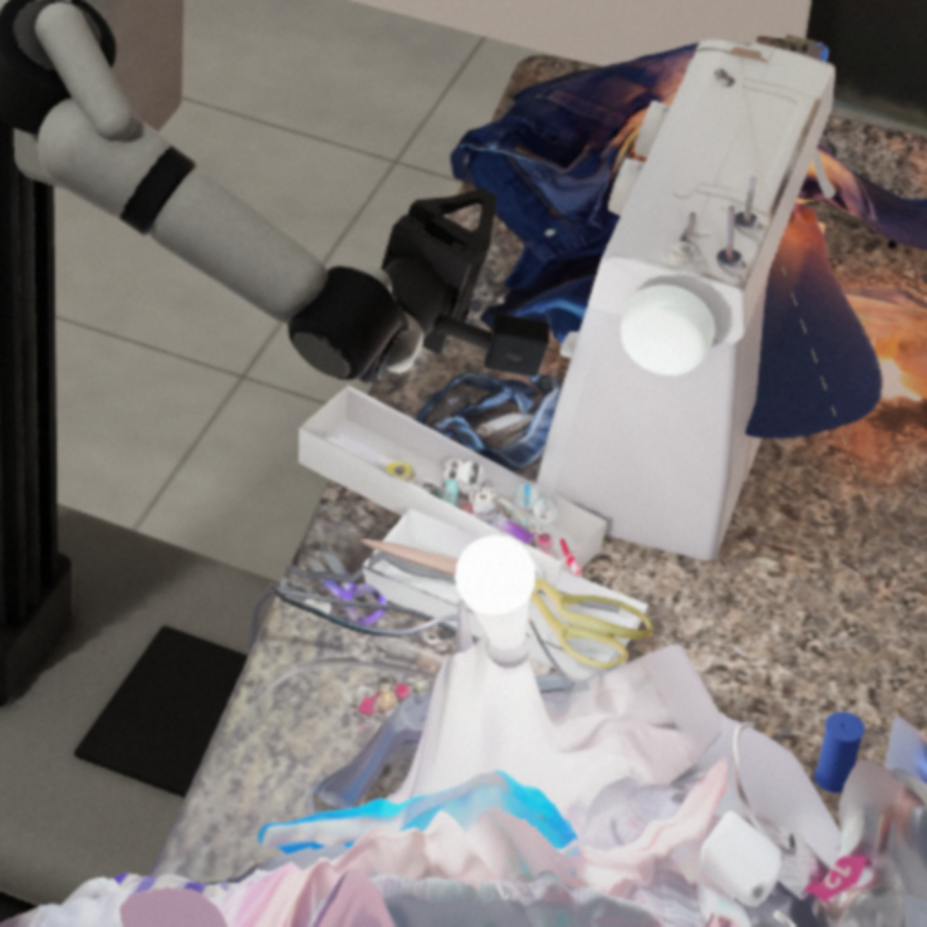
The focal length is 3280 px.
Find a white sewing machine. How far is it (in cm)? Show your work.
Position in the image: (700, 176)
Edges: (617, 538), (767, 36)
Span in the image = sqrt((767 - 617)^2 + (538 - 36)^2) = 524 px
Physical span: about 43.2 cm
Depth = focal length * physical span / span in the image = 3280 * 43.2 / 524 = 270.4 cm
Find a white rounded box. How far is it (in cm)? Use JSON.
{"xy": [739, 861], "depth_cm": 226.9}
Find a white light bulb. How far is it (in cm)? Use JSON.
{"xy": [490, 574], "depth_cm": 237.3}
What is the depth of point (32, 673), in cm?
335.6
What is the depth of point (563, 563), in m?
2.604
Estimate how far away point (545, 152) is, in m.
3.016
